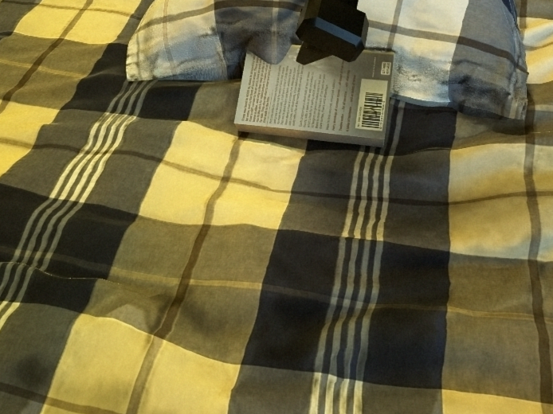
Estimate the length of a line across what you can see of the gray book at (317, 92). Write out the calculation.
Actual size ≈ 17.1 cm
Opposite edges: (240, 84), (388, 100)
Size in pixels = √((388 − 240)² + (100 − 84)²) = 149 px
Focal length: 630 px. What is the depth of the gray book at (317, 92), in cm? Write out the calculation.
Depth = focal length × actual size / size in pixels = 630 × 17.1 / 149 = 72.3 cm
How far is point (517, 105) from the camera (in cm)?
66.3
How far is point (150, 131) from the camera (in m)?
0.720
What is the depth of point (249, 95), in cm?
73.2
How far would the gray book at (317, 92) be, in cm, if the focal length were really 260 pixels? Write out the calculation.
Depth = focal length × actual size / size in pixels = 260 × 17.1 / 149 = 29.8 cm
